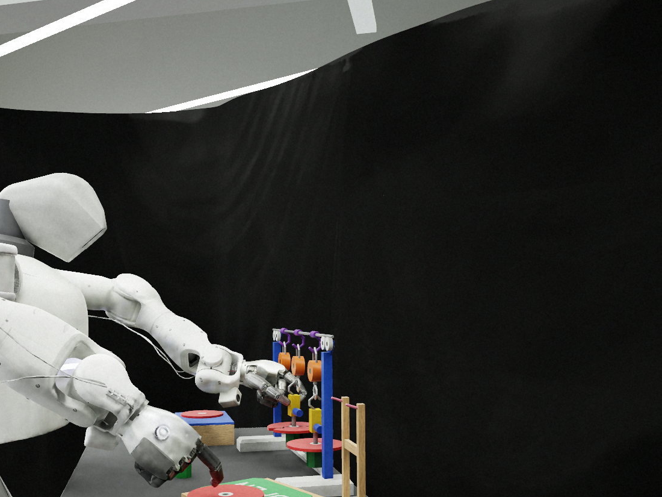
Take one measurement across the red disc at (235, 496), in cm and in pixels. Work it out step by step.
True size ≈ 12.2 cm
Edges: (187, 496), (264, 496)
Size in the image = 264 − 187 = 77 px
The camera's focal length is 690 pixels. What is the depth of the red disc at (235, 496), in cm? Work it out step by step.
Distance = focal length × true size ÷ size in the image = 690 × 12.2 ÷ 77 = 109.3 cm
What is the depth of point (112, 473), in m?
1.558
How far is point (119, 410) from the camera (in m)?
0.966
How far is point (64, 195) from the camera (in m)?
1.415
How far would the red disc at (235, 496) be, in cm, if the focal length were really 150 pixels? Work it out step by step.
Distance = focal length × true size ÷ size in the image = 150 × 12.2 ÷ 77 = 23.8 cm
